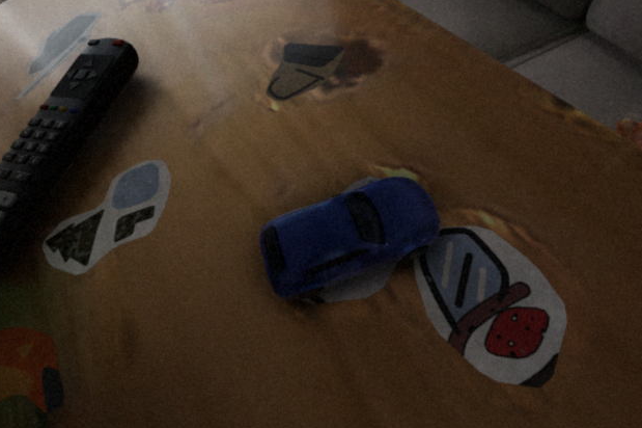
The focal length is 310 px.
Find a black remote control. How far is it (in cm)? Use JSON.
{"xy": [73, 119], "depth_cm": 17.3}
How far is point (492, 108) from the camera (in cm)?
14.3
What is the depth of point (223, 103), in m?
0.18
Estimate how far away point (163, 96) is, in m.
0.19
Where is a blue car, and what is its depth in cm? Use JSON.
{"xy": [364, 237], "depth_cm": 10.7}
